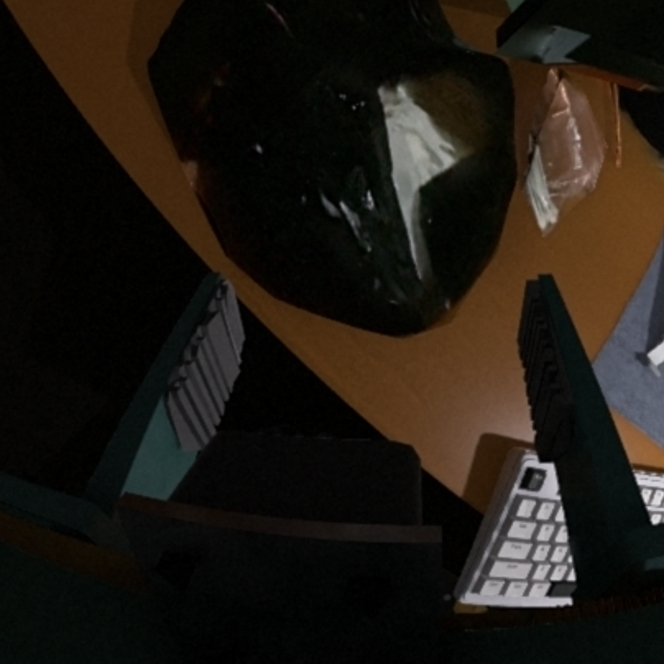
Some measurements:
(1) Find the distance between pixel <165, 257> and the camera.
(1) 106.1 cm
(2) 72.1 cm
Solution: (1) 106.1 cm
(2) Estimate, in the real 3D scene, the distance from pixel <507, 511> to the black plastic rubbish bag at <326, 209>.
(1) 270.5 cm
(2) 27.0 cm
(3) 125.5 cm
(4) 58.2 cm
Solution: (2) 27.0 cm
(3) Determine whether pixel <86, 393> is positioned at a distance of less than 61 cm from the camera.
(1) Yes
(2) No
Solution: (2) No
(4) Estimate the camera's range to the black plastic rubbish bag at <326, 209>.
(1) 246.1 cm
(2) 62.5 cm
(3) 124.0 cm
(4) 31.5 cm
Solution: (4) 31.5 cm
